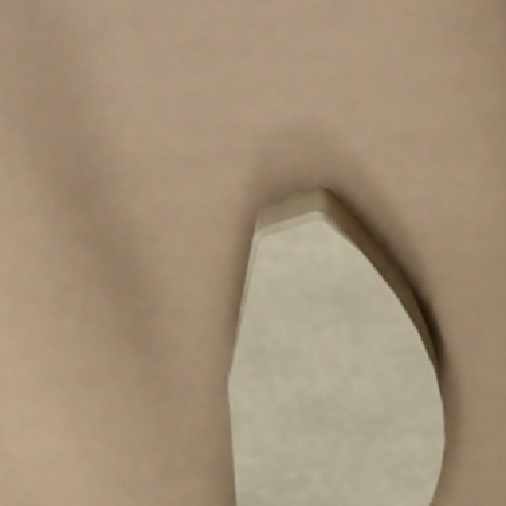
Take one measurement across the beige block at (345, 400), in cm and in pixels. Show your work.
Physical size ≈ 3.0 cm
Opposite edges: (229, 409), (441, 393)
Apparent size = √((441 − 229)² + (409 − 393)²) = 213 px
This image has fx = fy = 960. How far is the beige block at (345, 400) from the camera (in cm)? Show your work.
Depth = focal length × physical size ÷ apparent size = 960 × 3.0 ÷ 213 = 13.5 cm
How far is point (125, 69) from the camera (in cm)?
12.4
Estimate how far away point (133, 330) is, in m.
0.14
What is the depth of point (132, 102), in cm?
12.6
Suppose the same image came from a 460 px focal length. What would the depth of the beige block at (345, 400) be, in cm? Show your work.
Depth = focal length × physical size ÷ apparent size = 460 × 3.0 ÷ 213 = 6.5 cm
